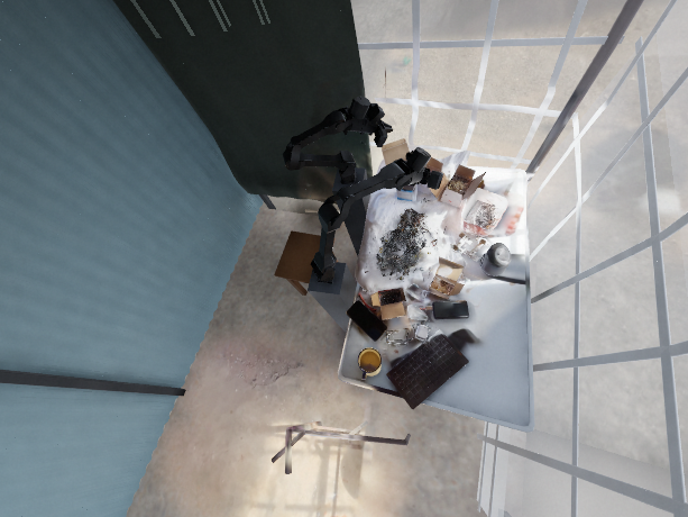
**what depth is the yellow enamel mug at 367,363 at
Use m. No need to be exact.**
1.2m

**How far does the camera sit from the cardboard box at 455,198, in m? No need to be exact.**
1.4m

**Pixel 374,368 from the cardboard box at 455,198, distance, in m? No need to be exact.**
0.7m

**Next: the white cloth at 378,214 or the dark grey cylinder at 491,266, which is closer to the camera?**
the dark grey cylinder

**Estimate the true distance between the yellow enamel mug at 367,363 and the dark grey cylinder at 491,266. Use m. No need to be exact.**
0.6m

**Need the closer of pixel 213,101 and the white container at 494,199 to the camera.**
the white container at 494,199

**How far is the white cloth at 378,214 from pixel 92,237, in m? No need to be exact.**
1.3m

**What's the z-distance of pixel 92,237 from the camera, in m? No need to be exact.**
1.5m

